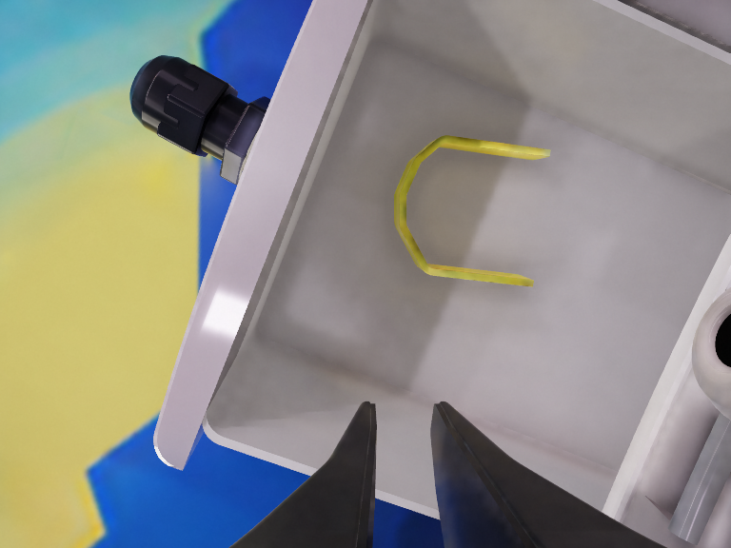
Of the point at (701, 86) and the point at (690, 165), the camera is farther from the point at (690, 165).
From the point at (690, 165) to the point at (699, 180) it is 0.01 m.
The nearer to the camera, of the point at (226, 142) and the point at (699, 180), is the point at (226, 142).
